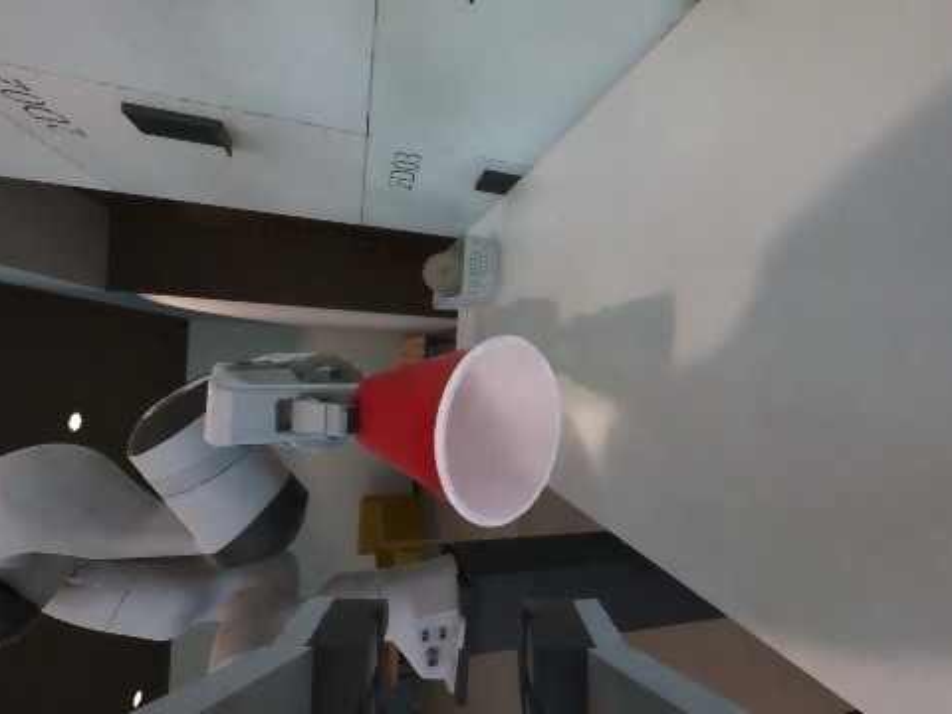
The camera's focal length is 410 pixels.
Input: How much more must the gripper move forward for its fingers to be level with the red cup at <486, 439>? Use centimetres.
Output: Around 18.8 centimetres to go.
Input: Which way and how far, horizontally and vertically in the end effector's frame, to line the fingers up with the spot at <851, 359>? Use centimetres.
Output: Go 17.9 centimetres to the right and 5.9 centimetres up.
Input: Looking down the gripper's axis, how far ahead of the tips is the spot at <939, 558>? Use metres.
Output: 0.077 metres.
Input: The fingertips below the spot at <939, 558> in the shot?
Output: Yes.
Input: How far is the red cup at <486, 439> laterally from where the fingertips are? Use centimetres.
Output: Close to 1.6 centimetres to the right.
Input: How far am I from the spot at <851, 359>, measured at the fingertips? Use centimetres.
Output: It's 21.5 centimetres.
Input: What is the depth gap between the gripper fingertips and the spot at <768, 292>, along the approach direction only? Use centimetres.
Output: 14.1 centimetres or so.
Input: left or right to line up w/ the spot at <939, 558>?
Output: For the spot at <939, 558>, it's right.
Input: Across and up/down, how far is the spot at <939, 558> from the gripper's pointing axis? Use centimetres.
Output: The alignment correction needed for the spot at <939, 558> in the gripper frame is 18.3 centimetres to the right and 1.8 centimetres down.
